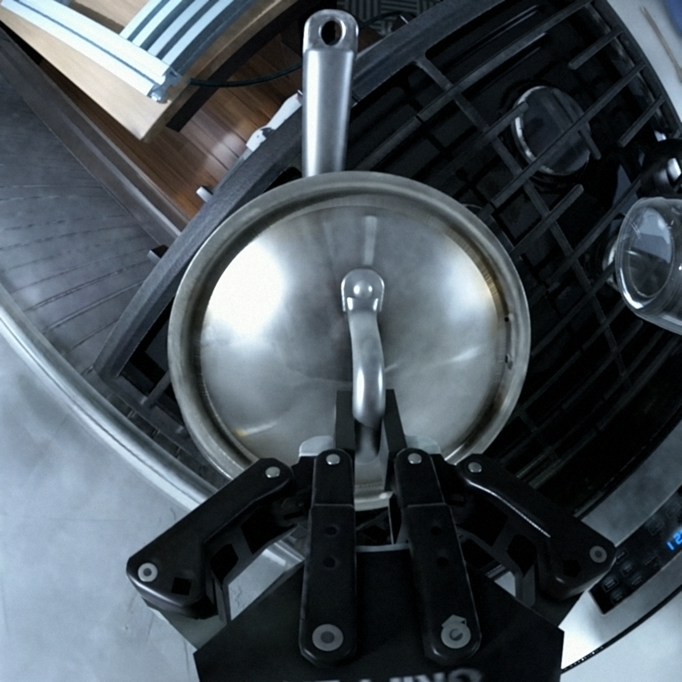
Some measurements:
Find the distance between pixel (219,119) and the camera. (Unit: inches)
=> about 39.9 inches
What's the camera depth reading for the steel pot near (322,77) in inches?
=> about 6.0 inches
What's the z-distance of the stove grate near (441,21) from the camera in inches?
=> about 8.6 inches
Do you think pixel (75,534) or pixel (547,164) is closer to the camera?
=> pixel (75,534)
Judging from the image, how far is the stove grate near (441,21) from pixel (26,530) in inches?
=> about 24.1 inches
How far is pixel (233,204) from me, looking through this camera in inches?
=> about 10.8 inches
Between pixel (124,73) and pixel (518,67), which is at greater depth?
=> pixel (518,67)
What's the camera depth reading for pixel (26,530) in inches?
=> about 8.0 inches
